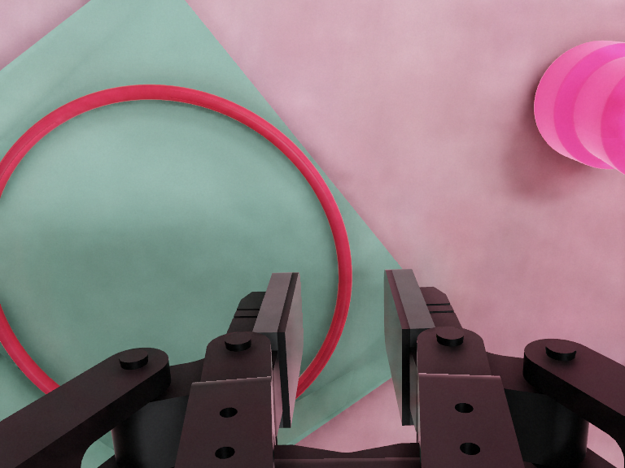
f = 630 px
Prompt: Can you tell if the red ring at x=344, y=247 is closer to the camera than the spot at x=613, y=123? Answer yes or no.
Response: No

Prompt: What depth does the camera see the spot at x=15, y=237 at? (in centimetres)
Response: Maybe 19.5 cm.

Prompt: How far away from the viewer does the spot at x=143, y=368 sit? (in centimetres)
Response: The spot at x=143, y=368 sits about 11.1 cm away.

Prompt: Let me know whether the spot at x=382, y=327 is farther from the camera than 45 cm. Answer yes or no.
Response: No

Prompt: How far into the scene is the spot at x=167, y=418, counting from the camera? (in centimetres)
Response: I'd say 11.1 cm.

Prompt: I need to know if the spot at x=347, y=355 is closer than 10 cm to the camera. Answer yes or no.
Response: No

